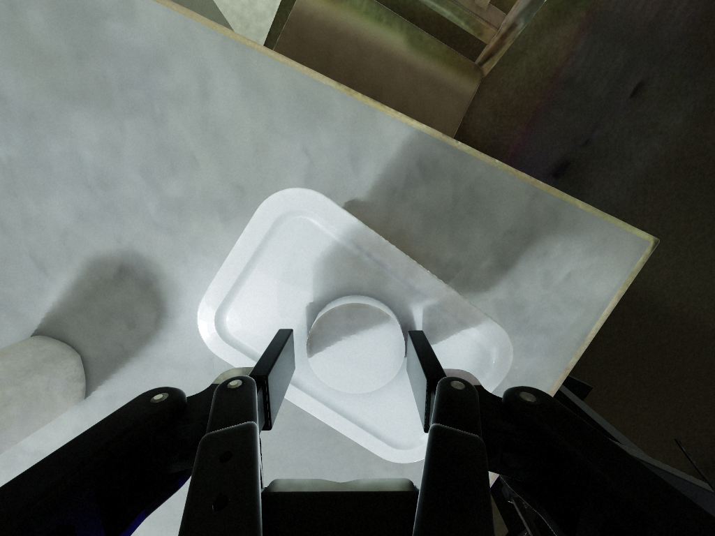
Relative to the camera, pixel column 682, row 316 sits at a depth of 108.9cm.
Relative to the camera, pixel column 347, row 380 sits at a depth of 13.1cm.
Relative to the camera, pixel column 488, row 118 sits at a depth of 94.7cm.
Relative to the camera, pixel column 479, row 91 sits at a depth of 93.0cm.
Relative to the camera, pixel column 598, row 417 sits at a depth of 72.6cm.
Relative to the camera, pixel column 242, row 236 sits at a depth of 12.7cm.
